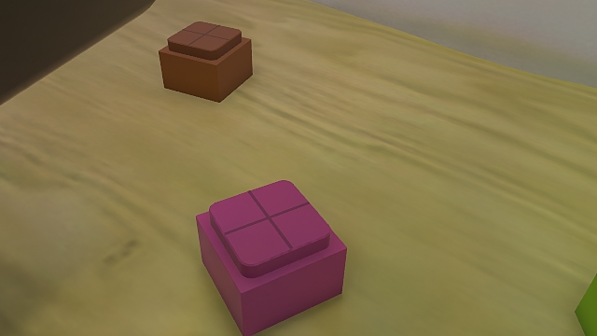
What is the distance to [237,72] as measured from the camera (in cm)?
23.9

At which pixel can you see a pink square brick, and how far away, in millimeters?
[256, 248], 128 millimeters

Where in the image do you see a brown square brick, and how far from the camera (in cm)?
(209,53), 22.2 cm

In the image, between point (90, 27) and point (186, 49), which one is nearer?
point (90, 27)

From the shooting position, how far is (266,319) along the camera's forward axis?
134mm

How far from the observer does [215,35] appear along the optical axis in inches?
9.17

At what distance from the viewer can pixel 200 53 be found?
0.734 feet

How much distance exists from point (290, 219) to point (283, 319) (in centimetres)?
2.8

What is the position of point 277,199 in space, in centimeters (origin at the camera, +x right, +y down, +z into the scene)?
(-0.6, 0.9, 14.3)

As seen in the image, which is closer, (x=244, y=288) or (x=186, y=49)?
(x=244, y=288)

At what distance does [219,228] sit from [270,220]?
14 millimetres

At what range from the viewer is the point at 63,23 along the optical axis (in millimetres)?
33

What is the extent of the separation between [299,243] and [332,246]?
0.011 metres

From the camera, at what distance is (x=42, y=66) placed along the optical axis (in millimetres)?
34

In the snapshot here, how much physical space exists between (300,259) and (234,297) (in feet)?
0.065

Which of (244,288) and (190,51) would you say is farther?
(190,51)

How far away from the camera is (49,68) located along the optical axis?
35 mm

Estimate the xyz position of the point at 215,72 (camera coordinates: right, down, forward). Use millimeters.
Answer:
(-37, -43, 223)

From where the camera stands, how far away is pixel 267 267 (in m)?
0.126
